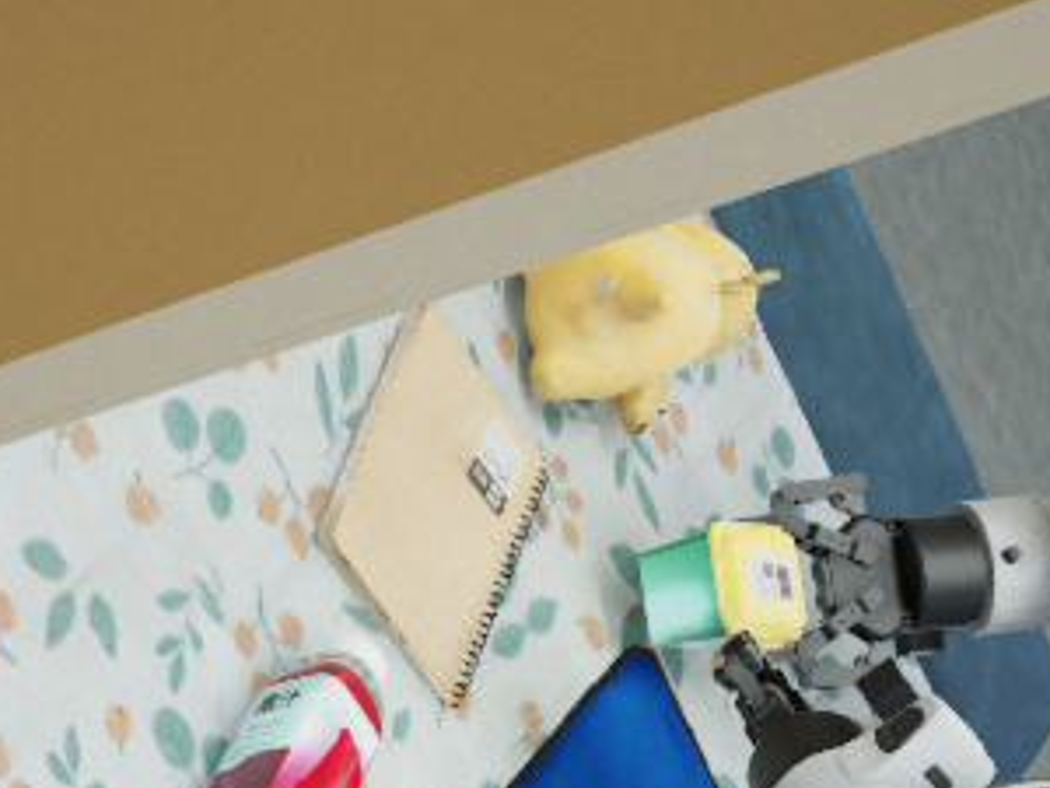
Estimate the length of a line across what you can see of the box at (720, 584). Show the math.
True size ≈ 10.2 cm
Endpoints: (640, 584), (800, 584)
Size in the image = 800 - 640 = 160 px
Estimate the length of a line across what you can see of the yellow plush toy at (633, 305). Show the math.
True size ≈ 13.1 cm
Endpoints: (578, 399), (681, 224)
Size in the image = √((681 - 578)² + (399 - 224)²) = 203 px
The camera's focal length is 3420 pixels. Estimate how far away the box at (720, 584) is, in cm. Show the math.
Distance from the camera = focal length · true size / size in the image = 3420 · 10.2 / 160 = 218.0 cm
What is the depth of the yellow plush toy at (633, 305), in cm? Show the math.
Distance from the camera = focal length · true size / size in the image = 3420 · 13.1 / 203 = 220.7 cm
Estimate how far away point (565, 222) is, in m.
0.877
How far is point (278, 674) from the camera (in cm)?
190.6
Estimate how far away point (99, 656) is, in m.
1.789
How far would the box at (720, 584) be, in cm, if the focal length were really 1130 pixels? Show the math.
Distance from the camera = focal length · true size / size in the image = 1130 · 10.2 / 160 = 72.0 cm
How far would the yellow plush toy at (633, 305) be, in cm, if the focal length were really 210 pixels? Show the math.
Distance from the camera = focal length · true size / size in the image = 210 · 13.1 / 203 = 13.6 cm
